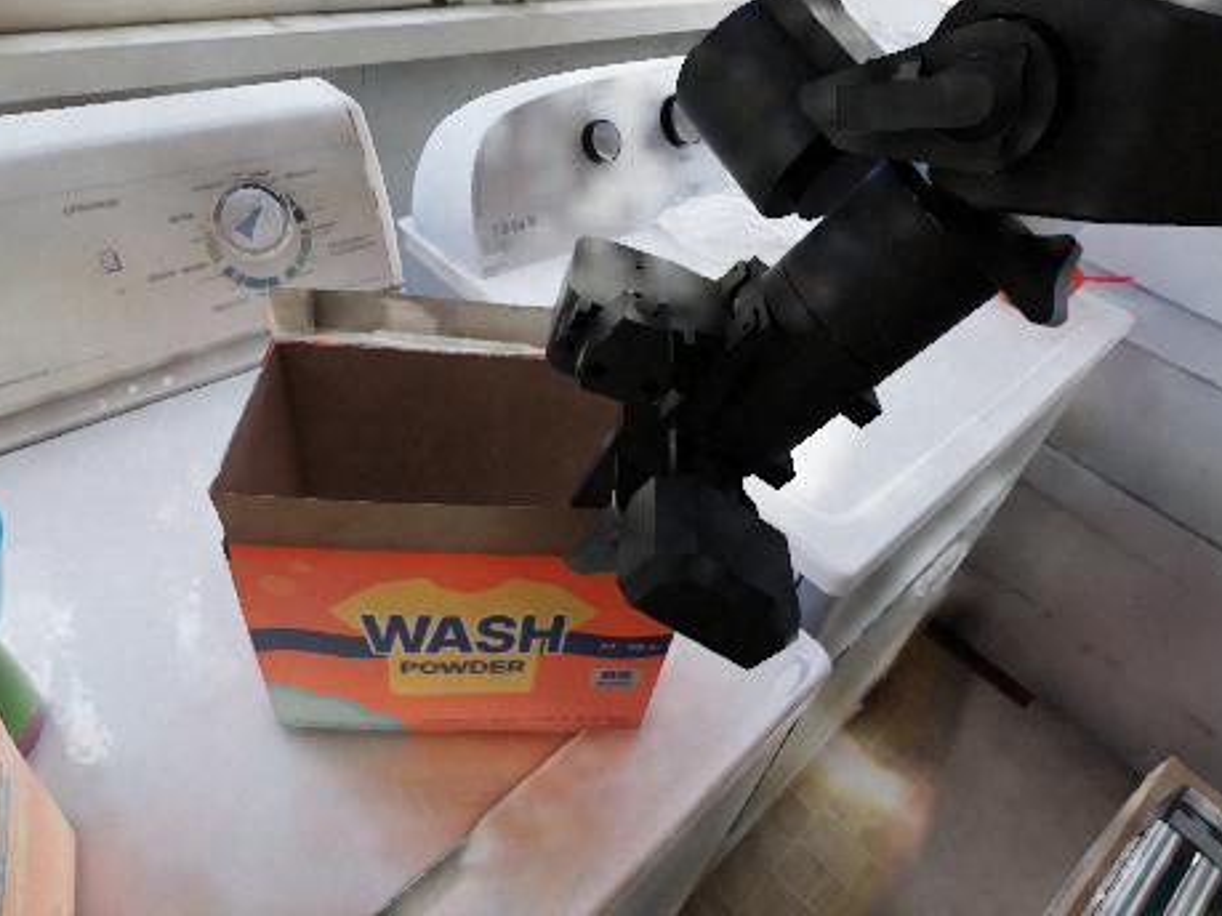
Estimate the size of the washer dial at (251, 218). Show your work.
True span ≈ 5.1 cm
Endpoints: (251, 189), (251, 249)
Span in pixels = 249 - 189 = 60 px
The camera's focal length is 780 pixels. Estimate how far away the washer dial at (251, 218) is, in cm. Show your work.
Distance = focal length × true span / span in pixels = 780 × 5.1 / 60 = 66.3 cm
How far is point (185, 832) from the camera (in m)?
0.41
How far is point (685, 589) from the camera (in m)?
0.23
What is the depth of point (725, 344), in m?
0.26
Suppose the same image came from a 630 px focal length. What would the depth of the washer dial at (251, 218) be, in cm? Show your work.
Distance = focal length × true span / span in pixels = 630 × 5.1 / 60 = 53.5 cm
